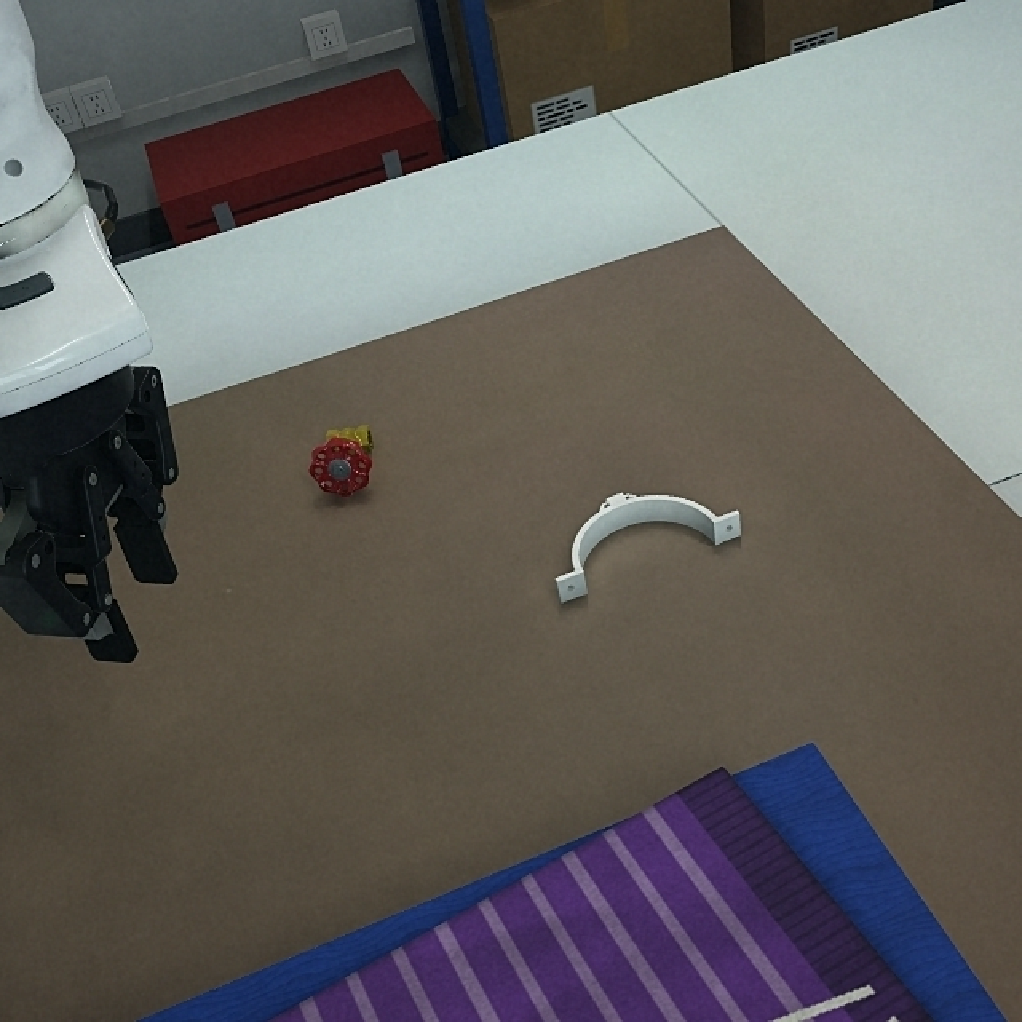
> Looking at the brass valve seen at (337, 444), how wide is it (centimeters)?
5.2 cm.
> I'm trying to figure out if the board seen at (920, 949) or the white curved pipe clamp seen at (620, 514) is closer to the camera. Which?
The board.
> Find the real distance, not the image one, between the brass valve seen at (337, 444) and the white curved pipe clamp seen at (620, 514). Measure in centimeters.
25.2 cm.
